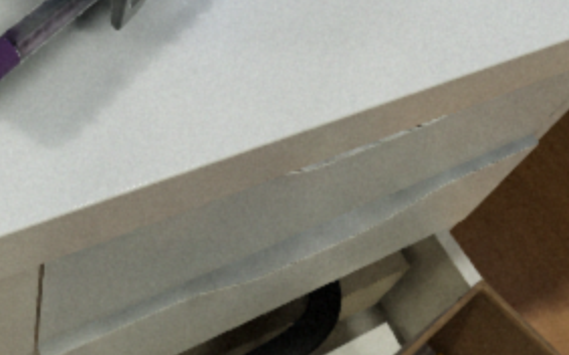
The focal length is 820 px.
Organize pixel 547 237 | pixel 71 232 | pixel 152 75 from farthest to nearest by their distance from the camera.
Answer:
pixel 547 237
pixel 152 75
pixel 71 232

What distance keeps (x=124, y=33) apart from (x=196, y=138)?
47 mm

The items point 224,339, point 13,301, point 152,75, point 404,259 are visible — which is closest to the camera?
point 152,75

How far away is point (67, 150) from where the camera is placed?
0.806 ft

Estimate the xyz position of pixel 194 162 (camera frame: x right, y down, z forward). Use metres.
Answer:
(-0.028, -0.005, 0.256)

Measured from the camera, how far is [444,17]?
32.3 cm

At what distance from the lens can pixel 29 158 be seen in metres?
0.24

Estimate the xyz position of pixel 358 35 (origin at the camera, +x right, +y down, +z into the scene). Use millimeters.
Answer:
(27, -53, 305)

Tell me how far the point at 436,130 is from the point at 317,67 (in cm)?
13.2

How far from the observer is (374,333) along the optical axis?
2.094 feet

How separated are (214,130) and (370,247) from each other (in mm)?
269

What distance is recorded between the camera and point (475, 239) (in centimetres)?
119.8

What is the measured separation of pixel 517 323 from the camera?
1.593ft

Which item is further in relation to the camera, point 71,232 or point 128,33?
point 128,33

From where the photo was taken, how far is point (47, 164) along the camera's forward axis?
0.24 m

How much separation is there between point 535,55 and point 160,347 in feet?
0.83

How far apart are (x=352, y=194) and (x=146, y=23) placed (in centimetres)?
17.8

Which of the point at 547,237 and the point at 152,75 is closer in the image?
the point at 152,75

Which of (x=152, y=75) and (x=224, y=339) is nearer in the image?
(x=152, y=75)

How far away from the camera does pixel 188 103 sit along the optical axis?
0.877ft

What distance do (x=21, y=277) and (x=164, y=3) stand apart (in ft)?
0.37

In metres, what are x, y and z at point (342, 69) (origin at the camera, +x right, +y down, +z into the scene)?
(0.020, -0.039, 0.294)

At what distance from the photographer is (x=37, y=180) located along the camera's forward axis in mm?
238
